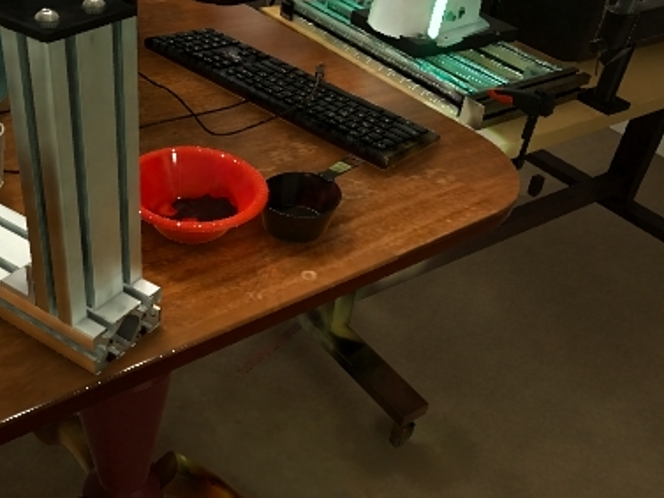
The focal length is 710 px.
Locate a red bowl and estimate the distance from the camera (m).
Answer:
(177,205), 0.736 m

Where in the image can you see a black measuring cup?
(302,199)

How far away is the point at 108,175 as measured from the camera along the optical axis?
0.490 m

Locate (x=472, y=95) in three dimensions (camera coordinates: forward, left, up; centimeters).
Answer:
(105.8, -20.9, 22.8)

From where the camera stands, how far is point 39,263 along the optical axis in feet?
1.652

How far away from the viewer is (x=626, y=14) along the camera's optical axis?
0.530 metres

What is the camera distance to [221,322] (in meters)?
0.612

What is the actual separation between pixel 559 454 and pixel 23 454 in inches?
43.58

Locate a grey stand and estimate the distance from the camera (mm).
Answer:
[67, 190], 459 mm

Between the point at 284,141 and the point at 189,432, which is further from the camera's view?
the point at 189,432

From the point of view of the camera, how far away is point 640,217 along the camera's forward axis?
6.867 feet

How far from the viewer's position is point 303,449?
1466 millimetres

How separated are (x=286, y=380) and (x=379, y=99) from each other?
2.588 feet

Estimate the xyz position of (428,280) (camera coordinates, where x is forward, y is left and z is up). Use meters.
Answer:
(1.991, -0.269, -0.088)

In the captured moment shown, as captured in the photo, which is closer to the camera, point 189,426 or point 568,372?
point 189,426

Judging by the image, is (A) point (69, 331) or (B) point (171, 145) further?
(B) point (171, 145)

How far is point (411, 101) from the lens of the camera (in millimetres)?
1055

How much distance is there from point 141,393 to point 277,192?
0.972 feet

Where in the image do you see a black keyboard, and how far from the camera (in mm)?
(279, 85), 982 mm

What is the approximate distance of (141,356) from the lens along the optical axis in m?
0.566

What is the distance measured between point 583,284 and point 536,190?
0.441m
